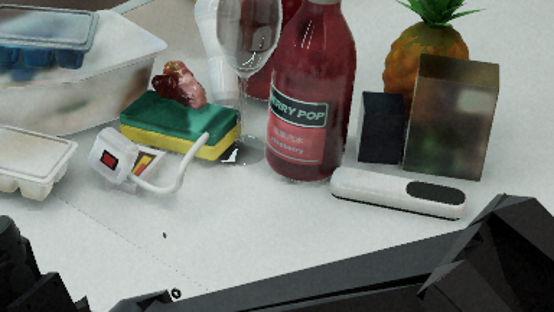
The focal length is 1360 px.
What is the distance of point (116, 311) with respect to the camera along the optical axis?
0.715 m

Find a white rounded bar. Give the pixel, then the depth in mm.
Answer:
(349, 182), 1341 mm

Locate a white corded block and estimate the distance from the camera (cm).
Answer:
(119, 158), 130.1 cm

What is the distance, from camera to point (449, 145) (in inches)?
54.05

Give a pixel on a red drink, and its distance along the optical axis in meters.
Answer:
[292,137], 1.332 meters

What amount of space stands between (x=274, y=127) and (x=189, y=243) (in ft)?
0.510

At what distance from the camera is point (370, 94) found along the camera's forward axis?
1.401 m

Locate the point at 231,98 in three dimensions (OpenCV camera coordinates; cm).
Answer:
(-4.8, -6.0, 142.6)

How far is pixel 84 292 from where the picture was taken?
1.191 m

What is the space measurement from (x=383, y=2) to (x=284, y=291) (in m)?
1.127

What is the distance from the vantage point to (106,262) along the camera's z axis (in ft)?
4.035

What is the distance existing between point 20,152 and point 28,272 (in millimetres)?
596

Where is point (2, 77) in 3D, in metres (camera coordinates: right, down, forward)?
(-0.270, -0.077, 1.328)

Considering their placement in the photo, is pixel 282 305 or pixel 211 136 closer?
pixel 282 305

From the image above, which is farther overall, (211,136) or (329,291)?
(211,136)

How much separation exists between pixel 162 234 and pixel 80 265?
89 mm

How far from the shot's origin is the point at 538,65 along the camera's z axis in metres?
1.613

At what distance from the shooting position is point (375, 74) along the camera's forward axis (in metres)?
1.562

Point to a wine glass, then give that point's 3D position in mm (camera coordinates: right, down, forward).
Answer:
(248, 0), at (-26, -145, 1278)

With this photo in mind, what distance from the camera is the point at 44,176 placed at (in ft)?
4.176

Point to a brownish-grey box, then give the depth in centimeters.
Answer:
[460,136], 136.6 centimeters

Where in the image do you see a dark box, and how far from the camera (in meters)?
(381, 145), 1.391 meters
